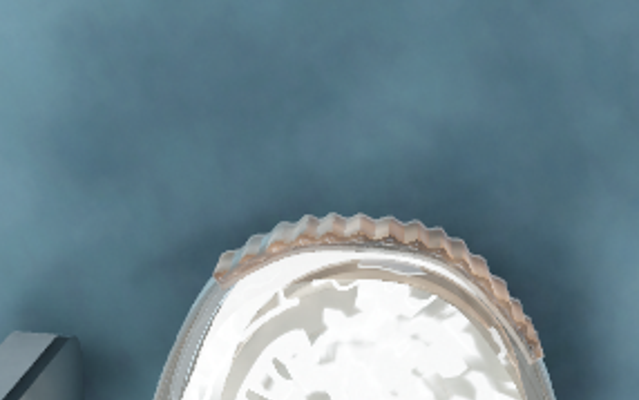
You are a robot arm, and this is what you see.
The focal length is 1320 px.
The surface at (x=70, y=396) sits 146 mm from the camera.
The surface at (x=456, y=260) is at a depth of 134 mm.
The distance of the surface at (x=14, y=331) from the surface at (x=456, y=260) is about 50 mm.
The depth of the surface at (x=70, y=385) is 145 mm.
From the viewpoint of this photo, the surface at (x=14, y=331) is 146 mm away.
The surface at (x=70, y=385) and the surface at (x=532, y=336) sit about 51 mm from each other.
The distance of the surface at (x=334, y=217) from the surface at (x=70, y=396) is about 36 mm.
